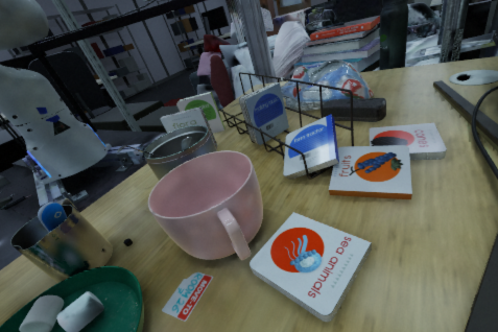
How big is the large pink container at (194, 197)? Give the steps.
Actual span ≈ 13.1 cm
Opposite edges: (148, 205), (262, 205)
Span in pixels = 262 - 148 = 114 px
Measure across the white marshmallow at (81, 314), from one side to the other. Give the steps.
Actual span ≈ 2.7 cm
Opposite edges: (72, 303), (88, 323)
Span in pixels = √((88 - 72)² + (323 - 303)²) = 26 px
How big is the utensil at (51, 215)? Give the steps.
Actual span ≈ 3.0 cm
Opposite edges: (44, 204), (58, 225)
Span in pixels = √((58 - 44)² + (225 - 204)²) = 25 px
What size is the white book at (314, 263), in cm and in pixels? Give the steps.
Actual span ≈ 10.0 cm
Opposite edges: (269, 239), (352, 284)
Span in pixels = √((352 - 269)² + (284 - 239)²) = 94 px
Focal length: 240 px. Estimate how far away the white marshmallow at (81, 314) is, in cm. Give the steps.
Depth = focal length · actual span / span in pixels = 240 · 2.7 / 26 = 24.9 cm
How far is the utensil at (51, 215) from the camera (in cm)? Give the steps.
Depth = focal length · actual span / span in pixels = 240 · 3.0 / 25 = 28.8 cm
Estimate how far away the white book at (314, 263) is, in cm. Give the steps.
Depth = focal length · actual span / span in pixels = 240 · 10.0 / 94 = 25.5 cm
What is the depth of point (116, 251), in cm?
35.6
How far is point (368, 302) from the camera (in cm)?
21.7
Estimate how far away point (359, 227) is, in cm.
28.5
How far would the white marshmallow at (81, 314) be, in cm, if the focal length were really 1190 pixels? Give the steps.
Depth = focal length · actual span / span in pixels = 1190 · 2.7 / 26 = 123.6 cm
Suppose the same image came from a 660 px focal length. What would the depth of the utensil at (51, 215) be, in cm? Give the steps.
Depth = focal length · actual span / span in pixels = 660 · 3.0 / 25 = 79.2 cm
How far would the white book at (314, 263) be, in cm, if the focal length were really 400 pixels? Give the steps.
Depth = focal length · actual span / span in pixels = 400 · 10.0 / 94 = 42.6 cm
